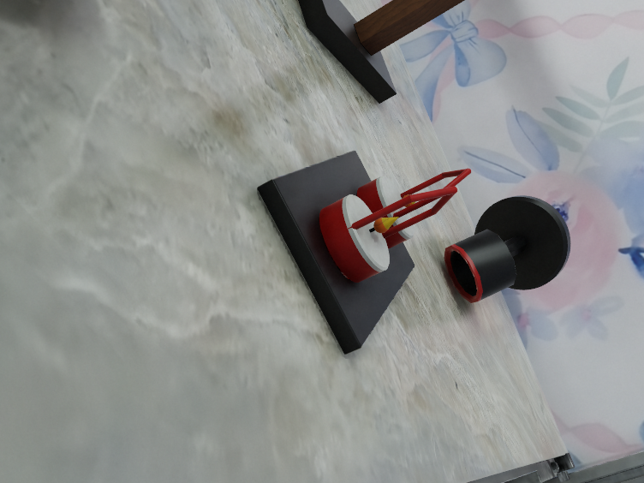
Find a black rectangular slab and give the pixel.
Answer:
(333, 297)

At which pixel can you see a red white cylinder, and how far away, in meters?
(348, 248), 0.294 meters

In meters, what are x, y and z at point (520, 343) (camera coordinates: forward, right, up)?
(0.669, 0.195, -0.101)

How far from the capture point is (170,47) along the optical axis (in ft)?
0.897

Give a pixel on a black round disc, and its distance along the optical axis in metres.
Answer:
(527,241), 0.626 metres

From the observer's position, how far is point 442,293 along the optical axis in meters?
0.482

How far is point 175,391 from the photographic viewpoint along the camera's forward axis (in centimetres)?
18.4

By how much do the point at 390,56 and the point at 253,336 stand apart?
0.559m

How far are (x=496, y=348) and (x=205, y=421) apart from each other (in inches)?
16.21

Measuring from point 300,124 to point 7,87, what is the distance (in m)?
0.207

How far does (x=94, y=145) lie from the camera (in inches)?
7.90

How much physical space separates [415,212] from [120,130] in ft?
1.089

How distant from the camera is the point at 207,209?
24.2cm

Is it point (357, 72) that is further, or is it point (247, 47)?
point (357, 72)

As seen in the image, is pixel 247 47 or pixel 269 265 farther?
pixel 247 47

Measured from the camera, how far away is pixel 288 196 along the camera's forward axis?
286mm

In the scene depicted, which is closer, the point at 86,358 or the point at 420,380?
the point at 86,358

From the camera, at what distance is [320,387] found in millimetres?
258

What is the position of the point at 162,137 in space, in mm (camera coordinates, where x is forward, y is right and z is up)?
(237, -55, 36)

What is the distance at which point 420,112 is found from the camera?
2.441ft
